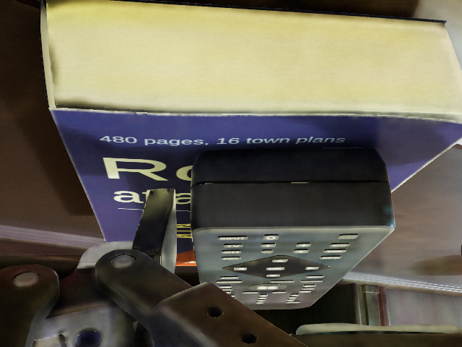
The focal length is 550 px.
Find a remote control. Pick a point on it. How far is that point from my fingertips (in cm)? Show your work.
Where the fingertips would meet: pixel (314, 204), depth: about 17.4 cm
Remote control: pixel (250, 245), depth: about 16.0 cm
Forward = object depth - fingertip depth = 16.0 - 17.4 = -1.4 cm
Right of the fingertips: about -2.1 cm
Down from the fingertips: about 1.1 cm
Total distance = sqrt(forward^2 + right^2 + down^2) = sqrt((-1.4)^2 + (-2.1)^2 + 1.1^2) = 2.8 cm
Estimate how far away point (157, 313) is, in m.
0.096
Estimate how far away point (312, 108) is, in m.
0.137
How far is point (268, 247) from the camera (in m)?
0.163
